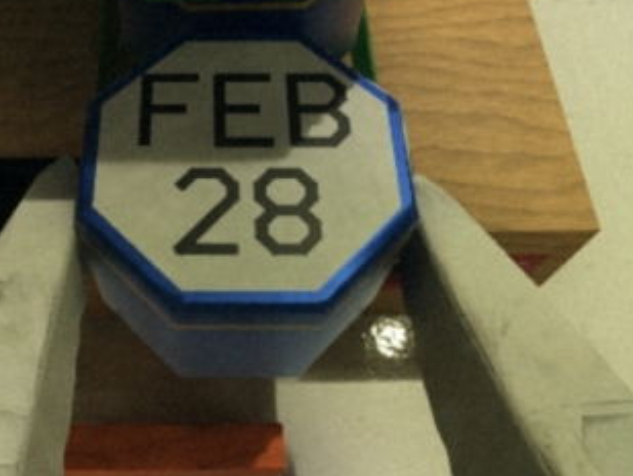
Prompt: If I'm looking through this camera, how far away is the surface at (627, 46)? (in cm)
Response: 25.6

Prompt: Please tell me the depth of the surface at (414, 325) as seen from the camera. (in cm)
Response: 11.5

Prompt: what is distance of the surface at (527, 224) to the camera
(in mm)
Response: 156

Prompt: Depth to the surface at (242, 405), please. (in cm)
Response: 17.8

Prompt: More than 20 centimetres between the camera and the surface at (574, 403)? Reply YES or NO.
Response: NO.

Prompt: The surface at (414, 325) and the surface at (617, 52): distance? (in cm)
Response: 17.9

